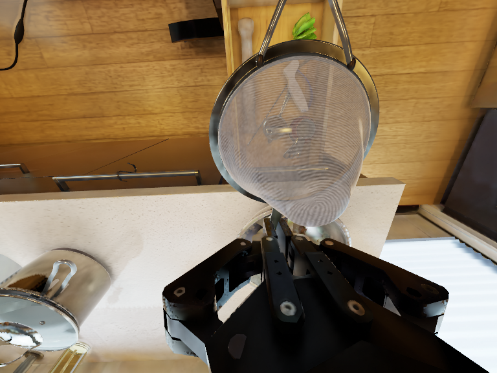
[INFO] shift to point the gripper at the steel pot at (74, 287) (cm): left 35, down 19
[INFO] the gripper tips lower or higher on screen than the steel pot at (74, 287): higher
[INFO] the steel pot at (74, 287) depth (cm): 34
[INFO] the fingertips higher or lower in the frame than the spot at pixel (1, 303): higher
